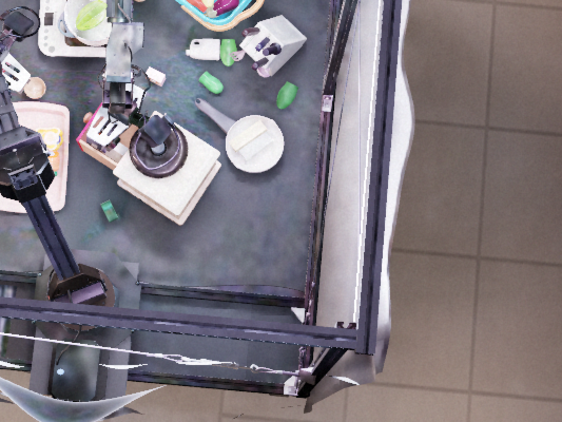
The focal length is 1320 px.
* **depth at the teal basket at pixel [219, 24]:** 2.59 m
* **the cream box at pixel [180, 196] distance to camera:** 2.54 m
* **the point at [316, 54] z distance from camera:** 2.71 m
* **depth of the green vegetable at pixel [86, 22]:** 2.64 m
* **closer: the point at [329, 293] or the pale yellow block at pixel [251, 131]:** the point at [329, 293]
